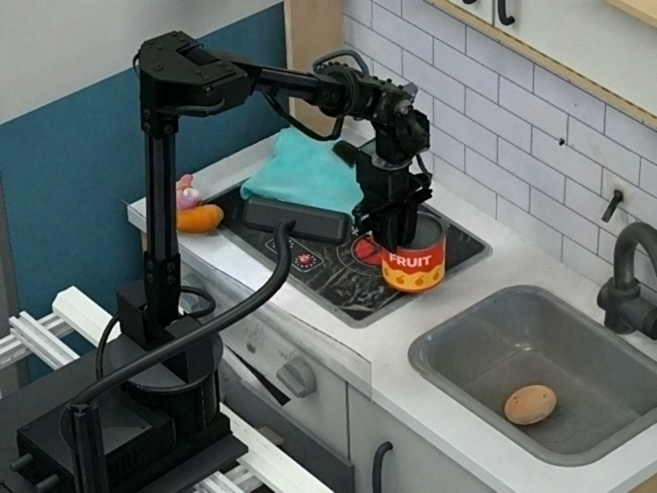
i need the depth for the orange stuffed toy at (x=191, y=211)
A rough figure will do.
The camera is 2.4m from the orange stuffed toy at (x=191, y=211).
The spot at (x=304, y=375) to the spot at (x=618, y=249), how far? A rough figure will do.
It's about 0.3m.
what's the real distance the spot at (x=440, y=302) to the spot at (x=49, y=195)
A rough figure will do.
It's about 0.4m.
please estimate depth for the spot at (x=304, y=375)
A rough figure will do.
2.3m.
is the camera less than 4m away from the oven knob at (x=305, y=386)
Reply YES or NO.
YES.
